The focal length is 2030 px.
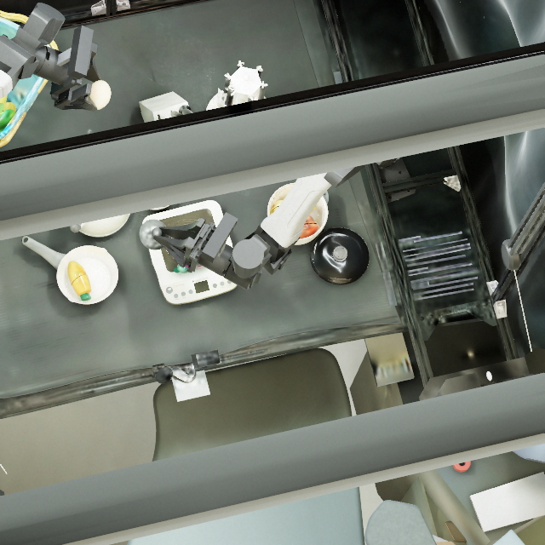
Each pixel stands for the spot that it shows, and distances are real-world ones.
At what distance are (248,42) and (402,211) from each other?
46.6cm

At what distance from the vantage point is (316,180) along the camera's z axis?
3.62 meters

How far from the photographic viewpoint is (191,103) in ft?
13.18

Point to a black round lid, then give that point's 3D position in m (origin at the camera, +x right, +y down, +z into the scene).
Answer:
(341, 245), at (0.135, -0.052, 3.938)

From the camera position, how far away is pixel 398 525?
3.96m

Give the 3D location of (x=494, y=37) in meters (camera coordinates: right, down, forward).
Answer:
(0.416, -0.440, 3.799)

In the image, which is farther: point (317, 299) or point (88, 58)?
point (317, 299)

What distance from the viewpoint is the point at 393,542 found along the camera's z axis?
395.0 cm

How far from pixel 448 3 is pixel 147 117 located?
0.62m

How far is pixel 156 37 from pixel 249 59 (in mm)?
193

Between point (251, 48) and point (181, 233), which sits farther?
point (251, 48)

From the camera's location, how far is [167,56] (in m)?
4.04

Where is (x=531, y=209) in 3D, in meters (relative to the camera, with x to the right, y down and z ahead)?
(0.390, -0.094, 3.046)

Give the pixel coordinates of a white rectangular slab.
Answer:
[519,502]

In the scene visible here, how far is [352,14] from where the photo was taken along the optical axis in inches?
161.65

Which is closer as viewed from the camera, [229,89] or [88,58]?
[88,58]

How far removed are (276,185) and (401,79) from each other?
1.32 m

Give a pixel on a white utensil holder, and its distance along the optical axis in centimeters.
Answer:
(243, 77), 382.6 centimeters

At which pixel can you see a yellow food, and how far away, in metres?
[83, 283], 3.846 metres

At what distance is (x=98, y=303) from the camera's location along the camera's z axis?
3875 millimetres

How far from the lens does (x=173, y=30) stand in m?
4.06
